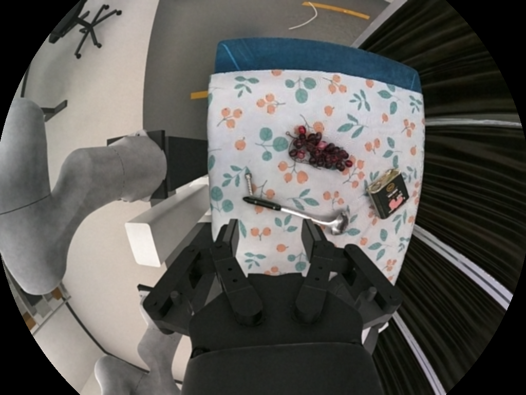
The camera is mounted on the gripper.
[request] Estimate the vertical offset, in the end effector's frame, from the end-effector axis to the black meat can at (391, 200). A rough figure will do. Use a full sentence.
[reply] In the gripper's frame, the vertical correction needed to align with the black meat can at (391, 200) is 6 cm down.
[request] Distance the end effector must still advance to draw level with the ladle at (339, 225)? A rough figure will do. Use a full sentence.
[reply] In the pointing direction, the distance still to close between the jaws and the ladle at (339, 225) is 20 cm.
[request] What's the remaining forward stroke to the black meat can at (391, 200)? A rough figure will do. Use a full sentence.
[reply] For the fingertips to be even with the black meat can at (391, 200), the arm must advance 21 cm.
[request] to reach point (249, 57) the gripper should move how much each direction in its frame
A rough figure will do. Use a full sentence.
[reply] For the jaws to reach point (249, 57), they need to travel 4 cm to the left, 26 cm up and 30 cm forward.
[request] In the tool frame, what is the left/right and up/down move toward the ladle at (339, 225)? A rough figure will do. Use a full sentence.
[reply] The sideways and vertical offset from the gripper's axis to the ladle at (339, 225) is 17 cm to the right and 12 cm down.
